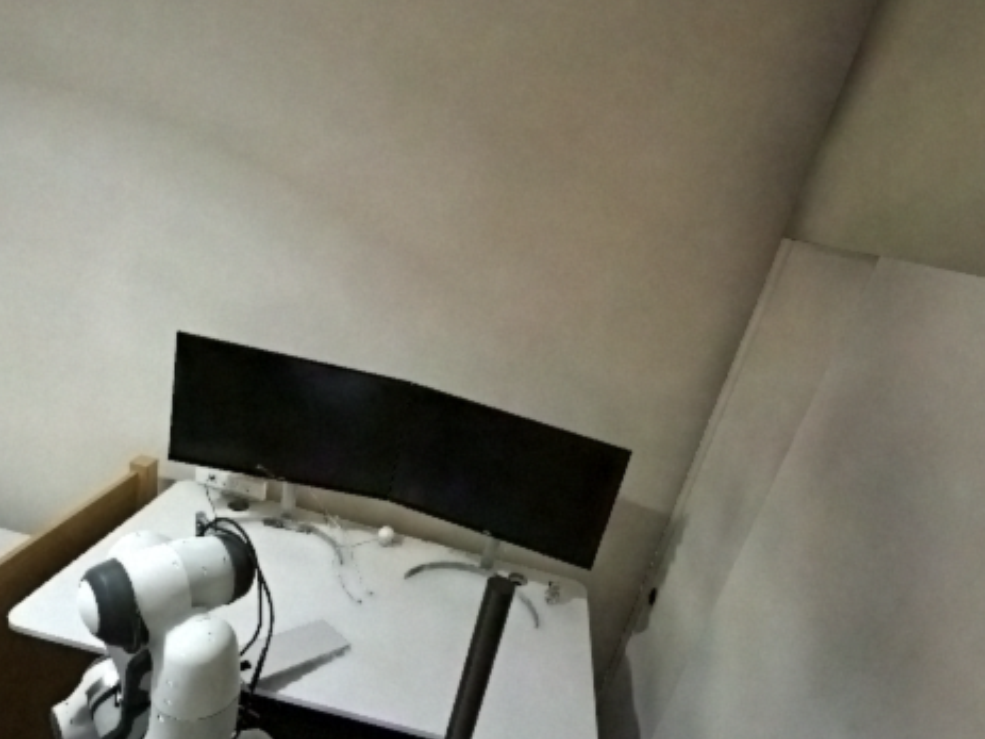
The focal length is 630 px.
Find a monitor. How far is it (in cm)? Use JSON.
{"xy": [505, 458], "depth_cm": 169.8}
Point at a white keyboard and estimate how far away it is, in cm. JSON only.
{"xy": [320, 646], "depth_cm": 148.1}
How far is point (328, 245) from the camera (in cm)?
173.0
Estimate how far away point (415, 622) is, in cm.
166.5
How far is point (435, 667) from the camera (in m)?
1.53
